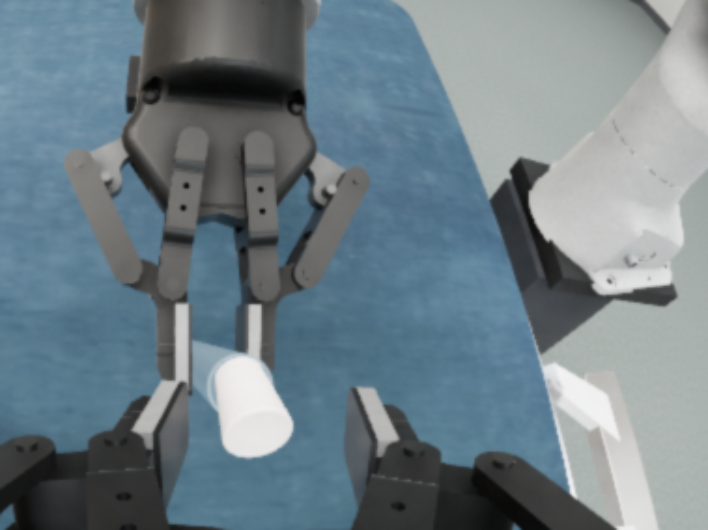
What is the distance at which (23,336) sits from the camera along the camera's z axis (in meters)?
0.357

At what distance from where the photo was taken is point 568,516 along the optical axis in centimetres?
8.9

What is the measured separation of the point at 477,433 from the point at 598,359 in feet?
4.373

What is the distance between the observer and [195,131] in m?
0.211

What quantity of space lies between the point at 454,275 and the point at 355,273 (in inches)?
4.09

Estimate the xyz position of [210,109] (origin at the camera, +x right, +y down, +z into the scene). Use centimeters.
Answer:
(-5.9, -6.6, 22.3)

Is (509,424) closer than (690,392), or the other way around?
(509,424)

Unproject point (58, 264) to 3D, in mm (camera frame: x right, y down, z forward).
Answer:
(-233, -4, 400)

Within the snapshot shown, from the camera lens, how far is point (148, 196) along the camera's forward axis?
465mm

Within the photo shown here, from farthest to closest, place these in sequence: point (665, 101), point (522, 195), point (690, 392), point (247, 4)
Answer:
point (690, 392) > point (522, 195) > point (665, 101) > point (247, 4)

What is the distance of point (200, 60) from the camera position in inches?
7.85

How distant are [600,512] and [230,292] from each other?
4.323ft

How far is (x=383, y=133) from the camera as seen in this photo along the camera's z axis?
2.030 ft

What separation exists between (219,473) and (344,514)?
95mm

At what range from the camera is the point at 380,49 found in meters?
0.725

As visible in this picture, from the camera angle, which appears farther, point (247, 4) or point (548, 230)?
point (548, 230)

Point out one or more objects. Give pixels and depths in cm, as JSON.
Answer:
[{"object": "small white cap", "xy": [251, 392], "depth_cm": 15.0}]

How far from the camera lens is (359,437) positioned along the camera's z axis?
0.435 ft
